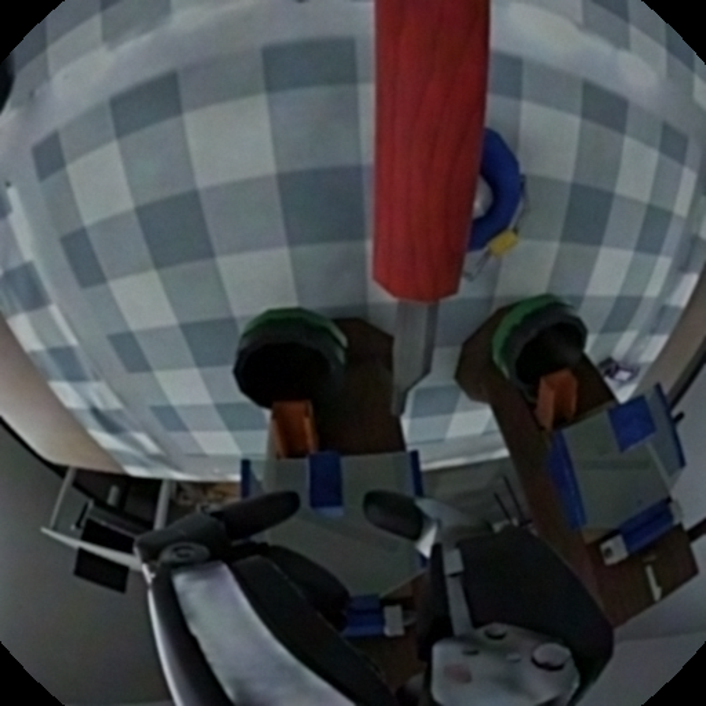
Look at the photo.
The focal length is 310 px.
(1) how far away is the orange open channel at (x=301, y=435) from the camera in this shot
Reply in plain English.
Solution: Its depth is about 7.3 inches.
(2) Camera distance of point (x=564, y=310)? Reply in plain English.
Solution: 6.4 inches from the camera.
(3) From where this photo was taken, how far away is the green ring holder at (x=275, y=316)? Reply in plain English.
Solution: It's roughly 6.4 inches from the lens.
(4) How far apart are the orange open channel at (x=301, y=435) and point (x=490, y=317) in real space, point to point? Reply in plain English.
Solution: I'd say 7.5 inches.
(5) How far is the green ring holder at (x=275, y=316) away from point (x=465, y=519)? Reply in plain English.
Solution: That's roughly 5.2 inches.
